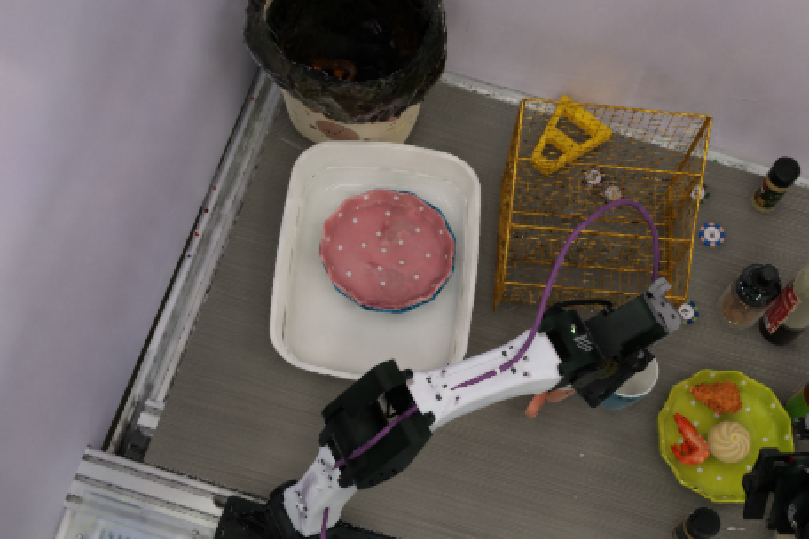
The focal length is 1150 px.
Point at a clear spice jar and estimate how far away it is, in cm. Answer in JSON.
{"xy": [735, 302], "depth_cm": 164.3}
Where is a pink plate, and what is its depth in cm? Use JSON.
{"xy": [373, 242], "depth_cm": 169.3}
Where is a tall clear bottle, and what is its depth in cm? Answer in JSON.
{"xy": [783, 327], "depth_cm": 164.1}
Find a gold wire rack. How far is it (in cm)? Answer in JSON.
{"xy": [502, 220], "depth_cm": 169.4}
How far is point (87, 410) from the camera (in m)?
1.559
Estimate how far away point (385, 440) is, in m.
1.173
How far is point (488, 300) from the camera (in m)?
1.703
